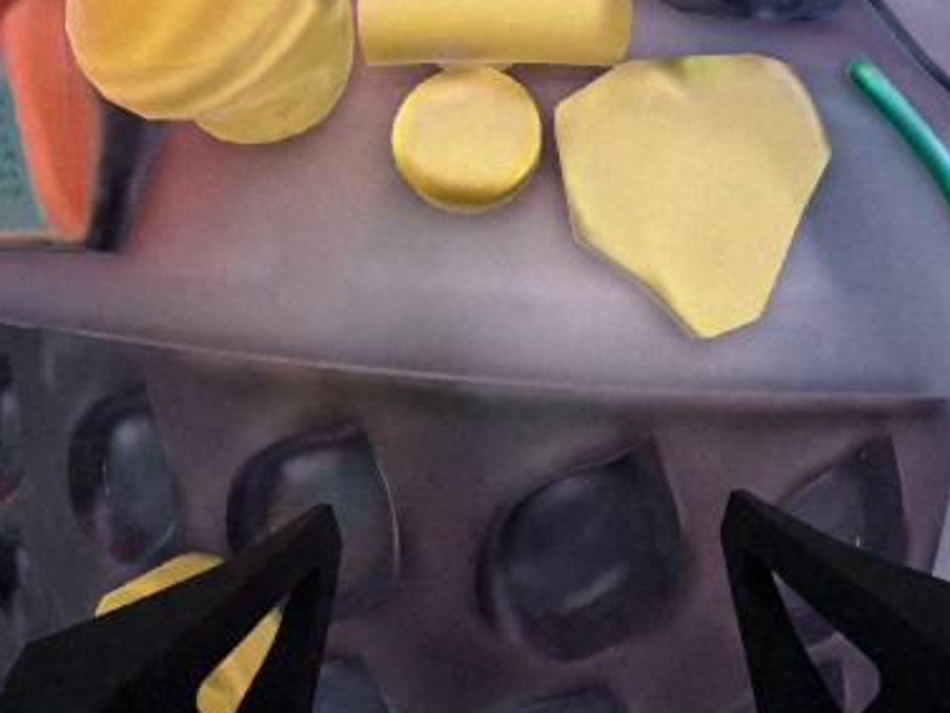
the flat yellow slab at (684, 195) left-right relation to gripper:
Right.
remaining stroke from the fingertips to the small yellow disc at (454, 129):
11.4 centimetres.
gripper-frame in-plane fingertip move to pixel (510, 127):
Left: 0.6 centimetres, then up: 7.9 centimetres.
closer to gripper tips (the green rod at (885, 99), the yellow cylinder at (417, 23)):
The yellow cylinder.
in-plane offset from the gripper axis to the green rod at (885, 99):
Right: 16.3 centimetres, then up: 10.5 centimetres.
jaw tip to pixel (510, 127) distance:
13.8 centimetres.
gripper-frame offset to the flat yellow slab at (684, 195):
Right: 5.7 centimetres, then up: 5.7 centimetres, then forward: 10.0 centimetres.
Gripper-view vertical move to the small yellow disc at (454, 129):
Up.
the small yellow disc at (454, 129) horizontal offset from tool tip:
Left: 2.6 centimetres.
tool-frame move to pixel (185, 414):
Left: 13.0 centimetres, then down: 1.7 centimetres, then forward: 6.2 centimetres.
